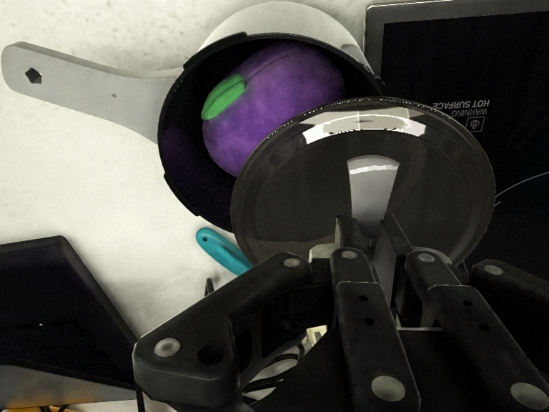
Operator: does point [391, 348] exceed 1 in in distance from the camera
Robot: Yes.
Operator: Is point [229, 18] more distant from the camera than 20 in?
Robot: No.
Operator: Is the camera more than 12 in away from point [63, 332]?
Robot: Yes.
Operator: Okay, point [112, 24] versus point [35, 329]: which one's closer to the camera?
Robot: Point [112, 24].
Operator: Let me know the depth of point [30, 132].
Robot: 11.4 in.
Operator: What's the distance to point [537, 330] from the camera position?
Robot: 4.7 in.
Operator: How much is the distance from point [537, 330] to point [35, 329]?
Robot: 16.9 in.
